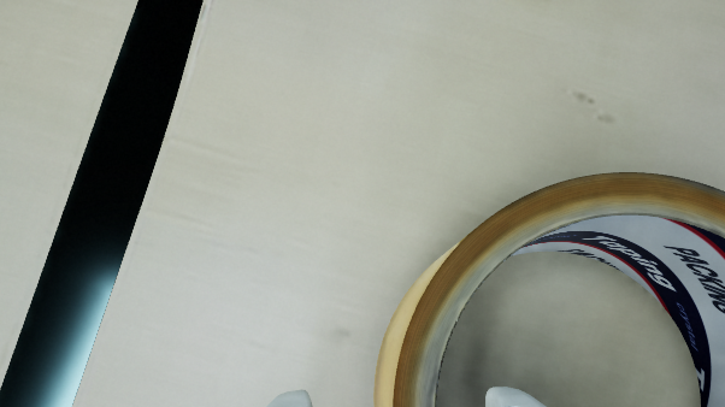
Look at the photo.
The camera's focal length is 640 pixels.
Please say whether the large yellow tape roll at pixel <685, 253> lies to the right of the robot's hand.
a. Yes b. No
a. Yes
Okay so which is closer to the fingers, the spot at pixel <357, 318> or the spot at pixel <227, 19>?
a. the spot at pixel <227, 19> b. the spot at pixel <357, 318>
b. the spot at pixel <357, 318>
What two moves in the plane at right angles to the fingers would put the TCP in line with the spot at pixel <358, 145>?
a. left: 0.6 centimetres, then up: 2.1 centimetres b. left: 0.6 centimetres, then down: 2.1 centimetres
a. left: 0.6 centimetres, then up: 2.1 centimetres
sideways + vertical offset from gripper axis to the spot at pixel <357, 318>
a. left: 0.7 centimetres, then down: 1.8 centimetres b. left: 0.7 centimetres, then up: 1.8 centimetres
a. left: 0.7 centimetres, then down: 1.8 centimetres
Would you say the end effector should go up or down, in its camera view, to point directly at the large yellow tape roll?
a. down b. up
b. up
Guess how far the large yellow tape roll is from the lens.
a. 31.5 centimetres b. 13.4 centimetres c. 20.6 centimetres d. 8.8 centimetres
b. 13.4 centimetres
